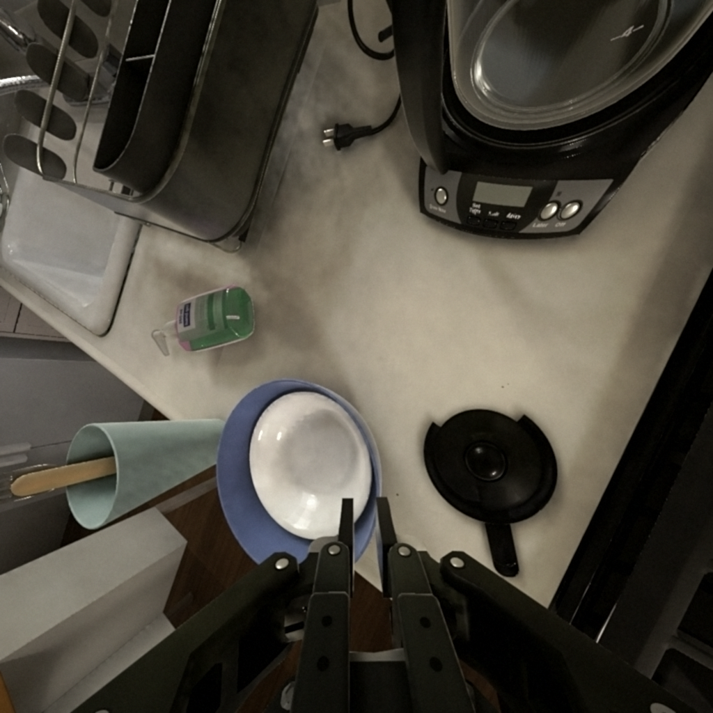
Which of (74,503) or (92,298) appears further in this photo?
(92,298)

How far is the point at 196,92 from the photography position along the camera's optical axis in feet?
0.62

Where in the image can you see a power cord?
(349, 133)

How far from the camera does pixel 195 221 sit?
9.71 inches

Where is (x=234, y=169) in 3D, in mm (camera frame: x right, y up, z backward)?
(-119, 182, -234)

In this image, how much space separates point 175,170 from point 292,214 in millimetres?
133

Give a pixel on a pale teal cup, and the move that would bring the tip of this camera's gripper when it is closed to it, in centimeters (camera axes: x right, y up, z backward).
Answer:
[138,465], offset (-19.7, -0.4, -7.5)

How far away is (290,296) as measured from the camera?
30.2cm

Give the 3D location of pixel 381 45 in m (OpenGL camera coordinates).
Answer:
(0.029, 0.361, -0.279)

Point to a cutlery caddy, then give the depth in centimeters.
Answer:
(132, 137), 17.5 centimeters

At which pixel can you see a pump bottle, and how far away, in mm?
(208, 316), 292 mm

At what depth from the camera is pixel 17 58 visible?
716 mm

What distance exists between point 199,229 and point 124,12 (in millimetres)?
605

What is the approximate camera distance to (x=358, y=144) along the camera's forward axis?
281 mm

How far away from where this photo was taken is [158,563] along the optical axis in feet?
3.01

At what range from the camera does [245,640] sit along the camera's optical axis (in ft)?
0.26

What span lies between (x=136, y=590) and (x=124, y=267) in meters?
1.17

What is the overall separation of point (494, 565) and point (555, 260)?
0.26 m

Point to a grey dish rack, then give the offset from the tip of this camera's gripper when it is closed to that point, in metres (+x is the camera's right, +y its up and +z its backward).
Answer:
[236,93], offset (-0.112, 0.326, -0.077)

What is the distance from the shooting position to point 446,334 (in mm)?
230

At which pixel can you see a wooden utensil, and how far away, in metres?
(49, 483), 0.215 metres

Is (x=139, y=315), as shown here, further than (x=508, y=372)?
Yes

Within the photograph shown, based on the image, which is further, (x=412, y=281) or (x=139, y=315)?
(x=139, y=315)
